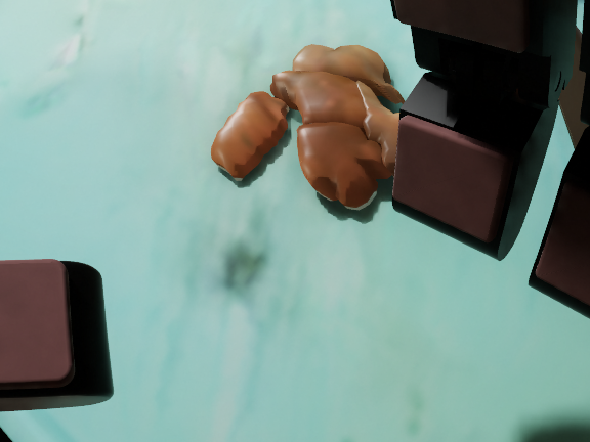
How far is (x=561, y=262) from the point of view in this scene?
8.5 cm

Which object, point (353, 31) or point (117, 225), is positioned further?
point (353, 31)

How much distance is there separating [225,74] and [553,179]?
0.445 ft

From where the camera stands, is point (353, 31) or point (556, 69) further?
point (353, 31)

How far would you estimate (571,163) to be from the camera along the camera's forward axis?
0.266 feet

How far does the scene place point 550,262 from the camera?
0.286 feet

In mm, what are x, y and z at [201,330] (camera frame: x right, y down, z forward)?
(-31, 37, 172)

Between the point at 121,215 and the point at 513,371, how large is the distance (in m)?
0.150

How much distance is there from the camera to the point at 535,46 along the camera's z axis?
0.071 metres

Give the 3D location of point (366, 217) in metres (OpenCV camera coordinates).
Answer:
(0.025, -0.001, 0.180)

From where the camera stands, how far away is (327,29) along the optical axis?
21.1 centimetres

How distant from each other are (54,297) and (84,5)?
0.210m

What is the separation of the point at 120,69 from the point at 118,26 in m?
0.028

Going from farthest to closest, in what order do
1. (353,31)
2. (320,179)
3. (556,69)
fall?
(353,31), (320,179), (556,69)

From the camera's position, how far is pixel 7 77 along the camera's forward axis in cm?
22.5

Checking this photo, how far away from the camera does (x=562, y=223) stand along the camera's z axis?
0.082 meters

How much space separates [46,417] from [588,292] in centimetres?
17.3

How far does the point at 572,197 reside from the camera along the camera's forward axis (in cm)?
7.9

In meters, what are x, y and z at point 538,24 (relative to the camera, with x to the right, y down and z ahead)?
(0.036, -0.028, 0.068)

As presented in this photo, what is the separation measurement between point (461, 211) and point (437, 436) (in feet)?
0.296

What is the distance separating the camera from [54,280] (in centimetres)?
8.0

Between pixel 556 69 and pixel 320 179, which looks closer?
pixel 556 69

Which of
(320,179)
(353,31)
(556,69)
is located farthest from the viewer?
(353,31)
